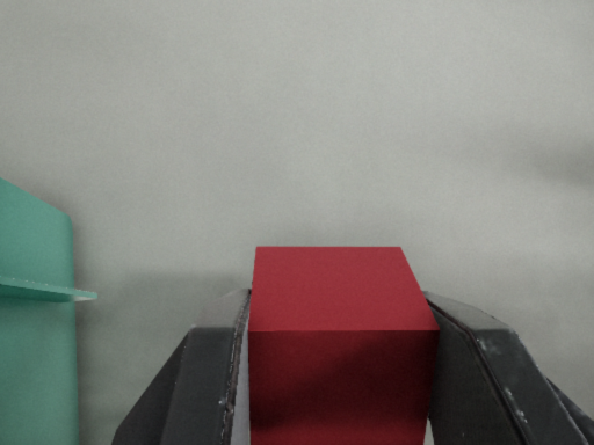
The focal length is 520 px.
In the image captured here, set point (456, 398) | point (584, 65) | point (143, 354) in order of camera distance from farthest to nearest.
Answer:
point (584, 65)
point (143, 354)
point (456, 398)

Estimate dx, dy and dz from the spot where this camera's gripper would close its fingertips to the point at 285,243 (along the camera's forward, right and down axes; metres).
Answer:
(0.050, -0.010, -0.008)

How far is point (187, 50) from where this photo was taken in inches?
6.53

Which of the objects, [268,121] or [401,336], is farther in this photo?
[268,121]

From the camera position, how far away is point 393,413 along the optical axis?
0.09 m

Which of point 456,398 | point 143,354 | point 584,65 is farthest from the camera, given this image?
point 584,65

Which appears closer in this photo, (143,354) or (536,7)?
(143,354)

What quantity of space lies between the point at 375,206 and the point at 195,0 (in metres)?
0.09

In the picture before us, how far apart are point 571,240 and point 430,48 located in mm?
75

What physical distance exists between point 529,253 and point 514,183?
0.02 metres

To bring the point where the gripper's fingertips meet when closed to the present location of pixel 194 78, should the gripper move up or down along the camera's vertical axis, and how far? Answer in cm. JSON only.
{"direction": "up", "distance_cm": 6.0}

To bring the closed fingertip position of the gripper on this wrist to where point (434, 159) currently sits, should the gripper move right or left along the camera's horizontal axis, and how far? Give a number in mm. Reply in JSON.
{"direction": "right", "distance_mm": 36}

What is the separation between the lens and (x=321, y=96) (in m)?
0.16

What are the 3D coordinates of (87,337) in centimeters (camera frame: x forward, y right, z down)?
(14.8, -5.9, 3.3)

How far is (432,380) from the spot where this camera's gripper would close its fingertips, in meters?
0.03

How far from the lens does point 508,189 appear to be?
6.33 inches

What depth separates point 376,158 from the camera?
0.16 metres

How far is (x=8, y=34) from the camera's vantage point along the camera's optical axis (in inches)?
6.49

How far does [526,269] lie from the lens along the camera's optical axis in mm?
156

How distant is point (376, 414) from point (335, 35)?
12.2 centimetres

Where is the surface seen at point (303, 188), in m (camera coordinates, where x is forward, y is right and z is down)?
(0.158, 0.002, -0.010)

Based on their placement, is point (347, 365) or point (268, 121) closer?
point (347, 365)

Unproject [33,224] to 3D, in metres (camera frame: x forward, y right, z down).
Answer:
(0.128, -0.065, 0.000)

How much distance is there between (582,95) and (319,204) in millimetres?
93

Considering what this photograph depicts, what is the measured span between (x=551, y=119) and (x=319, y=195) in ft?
0.26

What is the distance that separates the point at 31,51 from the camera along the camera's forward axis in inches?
6.46

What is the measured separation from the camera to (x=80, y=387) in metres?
0.14
